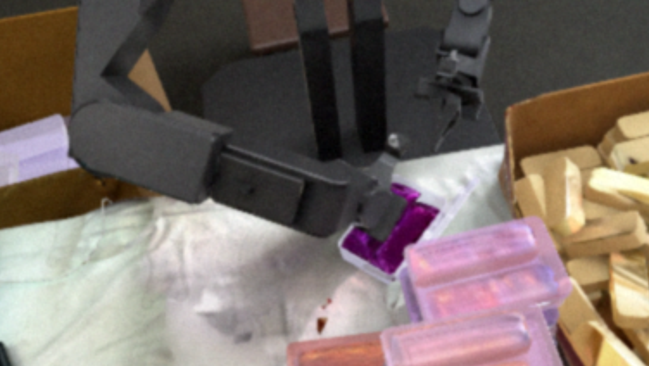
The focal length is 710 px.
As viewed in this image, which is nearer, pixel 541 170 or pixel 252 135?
pixel 541 170

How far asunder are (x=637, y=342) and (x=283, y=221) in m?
0.467

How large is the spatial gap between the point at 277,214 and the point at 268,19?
1.016 meters

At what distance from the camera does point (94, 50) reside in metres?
0.800

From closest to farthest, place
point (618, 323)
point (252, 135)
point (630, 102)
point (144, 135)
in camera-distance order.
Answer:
point (144, 135), point (618, 323), point (630, 102), point (252, 135)

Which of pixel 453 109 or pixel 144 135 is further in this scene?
pixel 453 109

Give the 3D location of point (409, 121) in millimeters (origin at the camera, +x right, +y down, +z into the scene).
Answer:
(182, -130, 1509)

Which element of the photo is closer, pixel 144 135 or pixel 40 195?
pixel 144 135

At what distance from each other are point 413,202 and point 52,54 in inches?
35.83

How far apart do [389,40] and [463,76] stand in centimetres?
59.6

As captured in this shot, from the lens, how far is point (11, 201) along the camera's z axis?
1.205m

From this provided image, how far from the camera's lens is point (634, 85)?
990 mm

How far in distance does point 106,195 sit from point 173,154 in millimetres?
526

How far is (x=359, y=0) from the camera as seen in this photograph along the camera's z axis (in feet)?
3.789

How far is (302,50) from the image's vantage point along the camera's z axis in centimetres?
121.6

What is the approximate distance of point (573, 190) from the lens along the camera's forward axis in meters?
0.959

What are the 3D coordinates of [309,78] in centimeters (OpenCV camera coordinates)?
(-2.6, -18.7, 127.1)

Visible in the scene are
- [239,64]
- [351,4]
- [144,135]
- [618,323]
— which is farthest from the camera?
[239,64]

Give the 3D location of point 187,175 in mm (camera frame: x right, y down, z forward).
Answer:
(-154, -9, 788)

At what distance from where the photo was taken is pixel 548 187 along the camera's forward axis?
98.9 cm

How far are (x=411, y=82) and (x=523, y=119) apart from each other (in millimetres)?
601

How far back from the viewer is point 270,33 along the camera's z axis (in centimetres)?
171.1

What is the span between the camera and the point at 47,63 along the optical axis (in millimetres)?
1547
